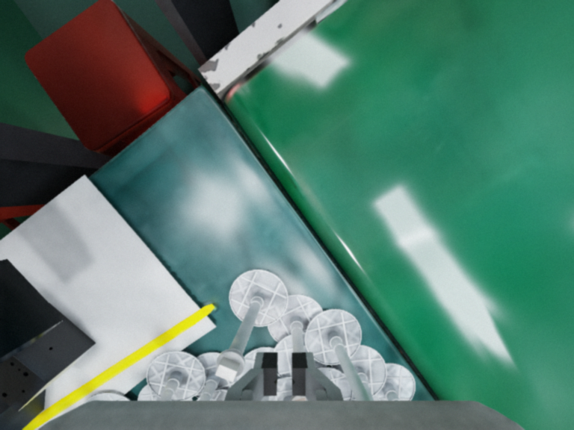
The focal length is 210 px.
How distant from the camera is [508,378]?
350mm

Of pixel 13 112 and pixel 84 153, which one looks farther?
pixel 13 112

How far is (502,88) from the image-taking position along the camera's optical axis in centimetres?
29.1

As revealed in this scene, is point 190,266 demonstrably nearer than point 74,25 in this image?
Yes

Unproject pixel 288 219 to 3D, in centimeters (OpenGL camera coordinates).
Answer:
(0.3, -0.6, -33.4)

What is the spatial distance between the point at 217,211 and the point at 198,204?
32mm

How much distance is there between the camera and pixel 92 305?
344 millimetres

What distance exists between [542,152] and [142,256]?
60.9 centimetres

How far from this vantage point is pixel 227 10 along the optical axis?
59.8 centimetres

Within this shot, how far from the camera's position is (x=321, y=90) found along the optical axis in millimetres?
292

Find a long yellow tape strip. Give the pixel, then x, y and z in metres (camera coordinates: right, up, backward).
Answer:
[190,320], at (-0.157, -0.172, -0.347)

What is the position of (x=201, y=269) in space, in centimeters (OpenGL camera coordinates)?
(-13.9, -8.9, -34.6)

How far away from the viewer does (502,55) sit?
11.23 inches

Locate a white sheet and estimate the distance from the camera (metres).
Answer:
(69, 249), 0.332 metres

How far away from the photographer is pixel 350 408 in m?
0.095

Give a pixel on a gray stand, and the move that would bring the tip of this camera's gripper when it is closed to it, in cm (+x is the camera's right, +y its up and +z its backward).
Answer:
(255, 303), offset (-4.4, -2.8, -16.5)

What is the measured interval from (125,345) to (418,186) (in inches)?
20.77

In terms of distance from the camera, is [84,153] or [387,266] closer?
[387,266]

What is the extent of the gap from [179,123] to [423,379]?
587mm

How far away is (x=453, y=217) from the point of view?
314mm
